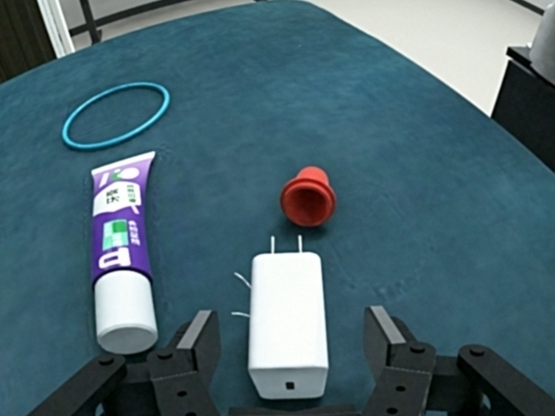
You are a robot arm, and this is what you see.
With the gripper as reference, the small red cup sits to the right.
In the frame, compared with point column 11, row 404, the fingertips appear higher.
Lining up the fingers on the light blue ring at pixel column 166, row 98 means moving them 0.122 metres left and 0.140 metres up.
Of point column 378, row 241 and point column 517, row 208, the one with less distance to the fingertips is point column 378, row 241.
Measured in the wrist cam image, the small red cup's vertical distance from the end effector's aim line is 0.044 metres up.
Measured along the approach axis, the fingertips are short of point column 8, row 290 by 0.053 metres.
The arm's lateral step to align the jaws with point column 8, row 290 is 0.198 metres left.
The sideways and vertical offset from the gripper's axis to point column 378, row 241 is 0.053 metres right and 0.023 metres up.
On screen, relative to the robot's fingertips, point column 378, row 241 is higher.
